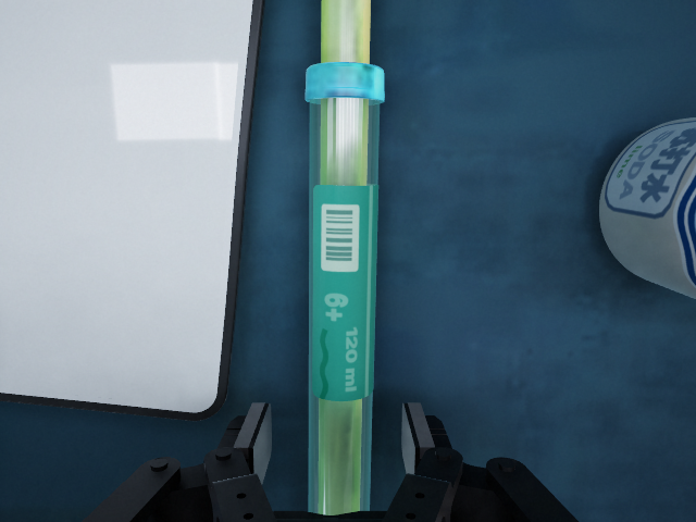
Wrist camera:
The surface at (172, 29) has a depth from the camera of twenty-one centimetres.
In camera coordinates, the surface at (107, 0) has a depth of twenty-one centimetres.
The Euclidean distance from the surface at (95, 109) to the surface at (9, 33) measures four centimetres.
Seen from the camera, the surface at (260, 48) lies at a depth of twenty-one centimetres.
